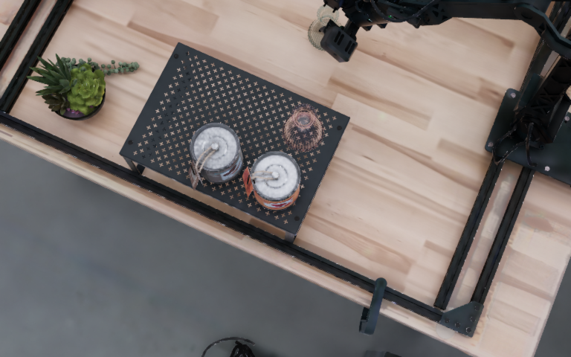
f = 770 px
A grasp on the pink glass candlestick holder at (301, 132) requires a jaw opening of about 7 cm.
Along the camera's viewing axis, the green potted succulent plant at (71, 98) is 136 cm out.
